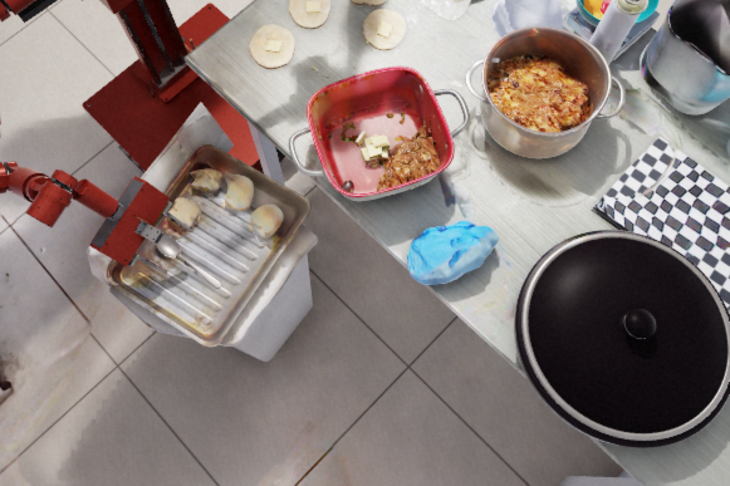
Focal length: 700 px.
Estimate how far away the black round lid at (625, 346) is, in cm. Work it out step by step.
Actual size: about 35.1 cm
Opposite edges: (625, 233), (625, 439)
Size in the image = 439 - 233 = 206 px
Distance = focal length * actual size / size in the image = 700 * 35.1 / 206 = 119.3 cm
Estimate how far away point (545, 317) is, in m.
1.192
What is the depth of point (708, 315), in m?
1.178
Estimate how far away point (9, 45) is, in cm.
269.8
